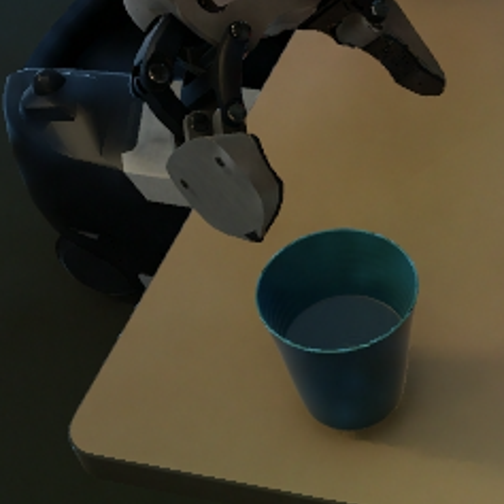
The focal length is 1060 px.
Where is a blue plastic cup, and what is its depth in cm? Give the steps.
Location: (364, 311)
Edge pixels: (309, 234), (395, 410)
Apparent size = √((395 − 309)² + (410 − 234)²) = 196 px
True size ≈ 10.0 cm
Depth = focal length × true size / apparent size = 1060 × 10.0 / 196 = 54.1 cm
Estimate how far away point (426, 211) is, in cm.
65.3
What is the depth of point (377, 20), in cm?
45.0
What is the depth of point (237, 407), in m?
0.561
